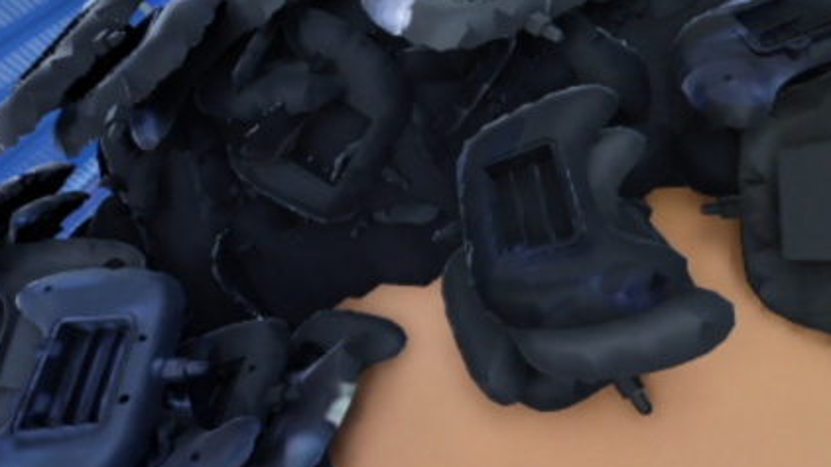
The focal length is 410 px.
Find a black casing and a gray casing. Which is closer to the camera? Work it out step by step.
Black casing: at (522, 276), depth ~ 18.0 cm
Gray casing: at (499, 2), depth ~ 20.4 cm
Compare the depths: 18.0 < 20.4
Closer: black casing
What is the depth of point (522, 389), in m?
0.205
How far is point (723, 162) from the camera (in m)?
0.235
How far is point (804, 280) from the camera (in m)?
0.199
